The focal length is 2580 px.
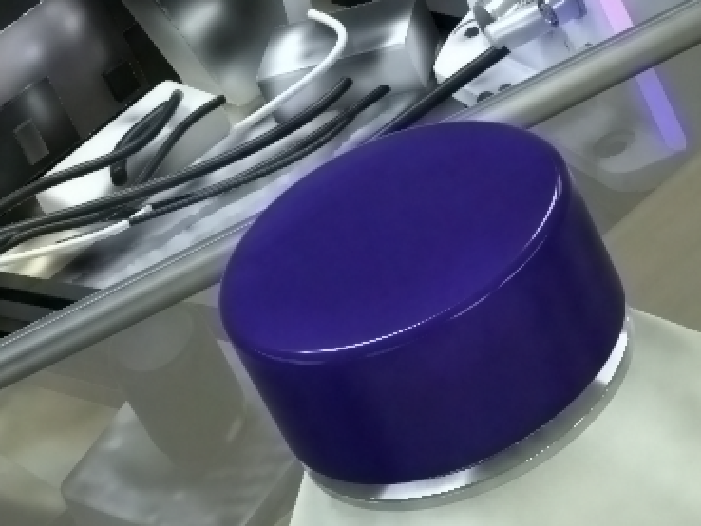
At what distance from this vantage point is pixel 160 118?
1151 mm

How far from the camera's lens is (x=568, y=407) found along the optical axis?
0.883 feet

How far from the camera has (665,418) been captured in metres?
0.275

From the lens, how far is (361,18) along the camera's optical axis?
1.137 metres

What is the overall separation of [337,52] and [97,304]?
2.357 feet

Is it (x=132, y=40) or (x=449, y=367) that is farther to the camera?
(x=132, y=40)

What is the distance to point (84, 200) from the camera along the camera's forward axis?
114.5 cm

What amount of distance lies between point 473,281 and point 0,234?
846mm

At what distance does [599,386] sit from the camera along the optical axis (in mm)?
270

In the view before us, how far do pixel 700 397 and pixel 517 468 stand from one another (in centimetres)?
2.6

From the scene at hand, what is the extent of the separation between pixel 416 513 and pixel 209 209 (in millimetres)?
843

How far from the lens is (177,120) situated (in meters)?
1.168

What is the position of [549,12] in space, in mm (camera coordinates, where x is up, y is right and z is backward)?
(91, 72, -939)

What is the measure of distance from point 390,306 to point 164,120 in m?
0.897

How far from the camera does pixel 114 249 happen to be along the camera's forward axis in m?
1.115

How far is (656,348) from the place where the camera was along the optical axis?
0.282 m

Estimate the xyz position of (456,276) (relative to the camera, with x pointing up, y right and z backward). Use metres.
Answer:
(-0.001, 0.011, -0.260)

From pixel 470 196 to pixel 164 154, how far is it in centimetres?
86.9

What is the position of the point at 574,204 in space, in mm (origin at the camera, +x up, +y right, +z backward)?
(6, 23, -267)
